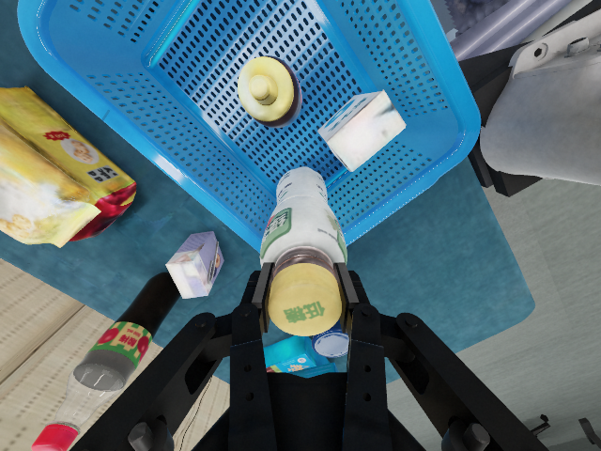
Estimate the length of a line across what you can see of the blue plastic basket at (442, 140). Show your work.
True span ~ 35.1 cm
Edge pixels: (110, 126), (480, 126)
Span in the image = 480 - 110 = 370 px
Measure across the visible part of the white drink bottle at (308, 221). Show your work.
True span ~ 5.4 cm
Edge pixels: (267, 223), (337, 221)
Span in the image = sqrt((337 - 267)**2 + (223 - 221)**2) = 70 px
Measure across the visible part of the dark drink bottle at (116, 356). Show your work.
True span ~ 6.1 cm
Edge pixels: (96, 341), (134, 371)
Span in the image = sqrt((134 - 96)**2 + (371 - 341)**2) = 48 px
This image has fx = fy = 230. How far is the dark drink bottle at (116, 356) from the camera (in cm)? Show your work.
Distance = focal length * true span / span in the image = 230 * 6.1 / 48 = 29.2 cm
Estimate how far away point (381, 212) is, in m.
0.258
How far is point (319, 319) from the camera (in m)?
0.123
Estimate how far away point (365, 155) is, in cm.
22.2
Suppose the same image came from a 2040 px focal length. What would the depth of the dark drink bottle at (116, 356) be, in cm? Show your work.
Distance = focal length * true span / span in the image = 2040 * 6.1 / 48 = 259.2 cm
